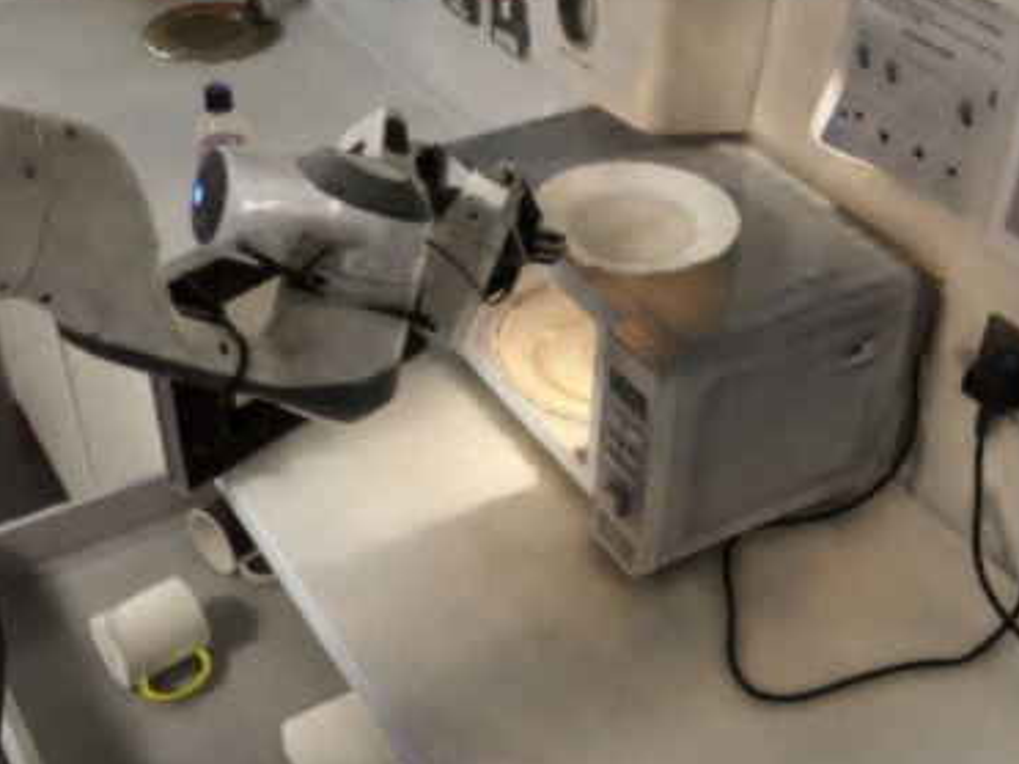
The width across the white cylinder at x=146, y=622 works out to 0.11 meters.
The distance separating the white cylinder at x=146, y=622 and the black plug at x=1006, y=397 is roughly 0.85 meters.
